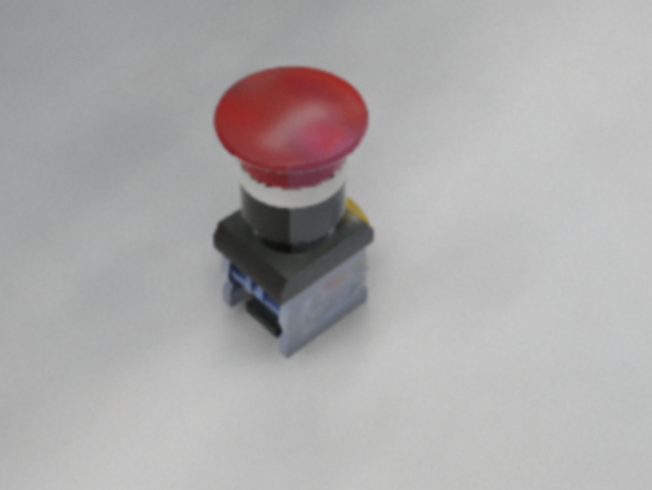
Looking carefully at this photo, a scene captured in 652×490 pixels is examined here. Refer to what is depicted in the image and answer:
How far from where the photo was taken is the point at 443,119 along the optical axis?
0.389 m

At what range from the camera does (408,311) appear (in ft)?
1.083

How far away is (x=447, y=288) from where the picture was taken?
336mm

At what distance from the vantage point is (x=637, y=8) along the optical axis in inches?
17.15

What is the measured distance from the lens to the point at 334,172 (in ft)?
0.919

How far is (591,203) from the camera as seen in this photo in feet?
1.186

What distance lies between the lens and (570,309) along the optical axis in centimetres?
33.1

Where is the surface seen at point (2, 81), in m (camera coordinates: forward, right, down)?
(0.402, -0.119, -0.060)

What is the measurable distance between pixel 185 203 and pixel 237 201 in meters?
0.017

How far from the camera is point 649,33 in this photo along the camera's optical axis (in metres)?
0.424

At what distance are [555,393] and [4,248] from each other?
0.174 metres

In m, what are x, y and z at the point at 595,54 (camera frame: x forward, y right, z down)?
(0.415, 0.102, -0.072)

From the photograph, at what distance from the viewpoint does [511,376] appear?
0.314 meters

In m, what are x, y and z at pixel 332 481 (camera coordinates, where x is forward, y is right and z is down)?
(0.291, 0.002, 0.062)
